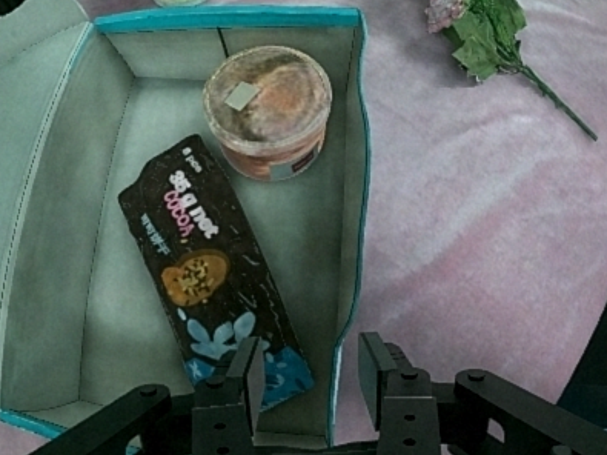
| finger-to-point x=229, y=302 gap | 124 millimetres |
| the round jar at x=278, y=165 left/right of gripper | left |
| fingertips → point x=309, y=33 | 219 millimetres |
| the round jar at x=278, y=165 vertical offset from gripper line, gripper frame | 81 millimetres up |
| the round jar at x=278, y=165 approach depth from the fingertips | 142 millimetres |
